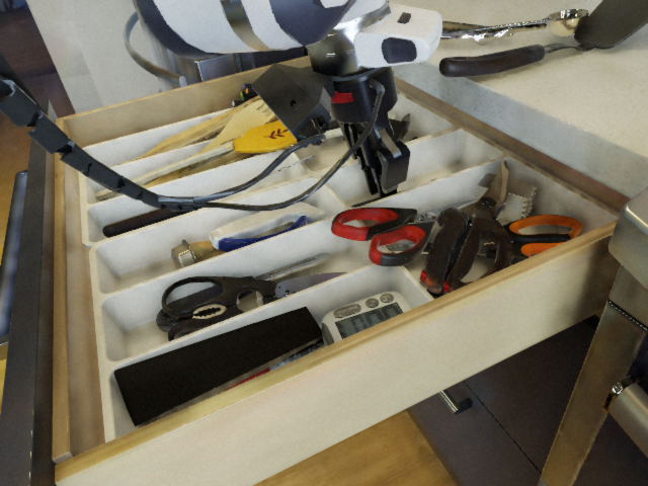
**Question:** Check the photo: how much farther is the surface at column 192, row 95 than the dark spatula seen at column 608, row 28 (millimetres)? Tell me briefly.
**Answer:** 259 mm.

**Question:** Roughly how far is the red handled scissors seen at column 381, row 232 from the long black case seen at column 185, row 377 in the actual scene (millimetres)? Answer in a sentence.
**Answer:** That's roughly 227 mm.

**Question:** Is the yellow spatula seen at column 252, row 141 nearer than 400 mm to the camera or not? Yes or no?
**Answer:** no

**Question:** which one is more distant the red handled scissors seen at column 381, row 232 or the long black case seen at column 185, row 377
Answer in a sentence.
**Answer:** I'd go with the red handled scissors.

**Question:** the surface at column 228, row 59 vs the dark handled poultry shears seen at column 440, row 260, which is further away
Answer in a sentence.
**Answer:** The surface at column 228, row 59 is the more distant one.

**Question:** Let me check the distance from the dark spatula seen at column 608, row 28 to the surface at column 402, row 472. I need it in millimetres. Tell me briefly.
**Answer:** About 950 mm, straight-line.

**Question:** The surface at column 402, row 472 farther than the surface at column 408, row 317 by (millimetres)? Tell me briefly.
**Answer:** Estimated 733 mm.

